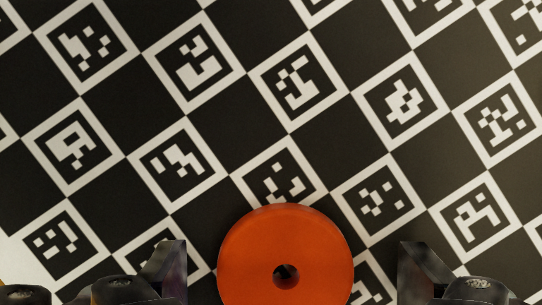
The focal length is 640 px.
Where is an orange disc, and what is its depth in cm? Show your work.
Location: (253, 255)
Edge pixels: (218, 253), (351, 253)
Size in pixels = 351 - 218 = 133 px
Real size ≈ 3.6 cm
Distance = focal length · real size / size in pixels = 640 · 3.6 / 133 = 17.3 cm
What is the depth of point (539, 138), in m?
0.177
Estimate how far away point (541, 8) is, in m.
0.170
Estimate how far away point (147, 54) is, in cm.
16.8
